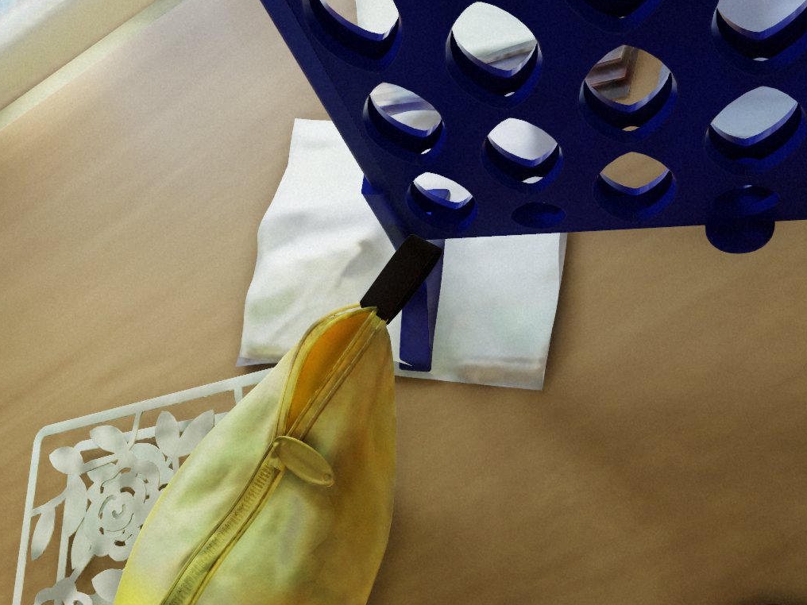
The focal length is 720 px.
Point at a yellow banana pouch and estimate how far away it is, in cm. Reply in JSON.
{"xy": [283, 564], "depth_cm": 26.1}
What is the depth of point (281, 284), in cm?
38.3
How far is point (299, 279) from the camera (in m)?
0.38
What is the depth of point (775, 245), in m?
0.30
